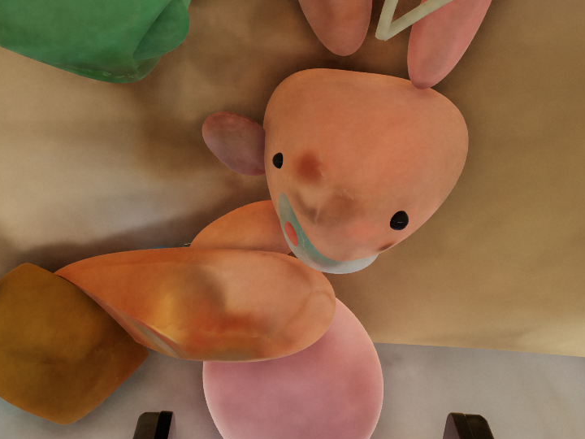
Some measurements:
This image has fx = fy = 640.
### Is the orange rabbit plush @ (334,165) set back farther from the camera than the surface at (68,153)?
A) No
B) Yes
A)

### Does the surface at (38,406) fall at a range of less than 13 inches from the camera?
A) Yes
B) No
A)

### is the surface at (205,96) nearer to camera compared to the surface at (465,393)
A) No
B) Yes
B)

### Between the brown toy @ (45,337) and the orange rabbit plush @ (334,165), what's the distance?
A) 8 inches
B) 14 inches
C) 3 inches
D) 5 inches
C)

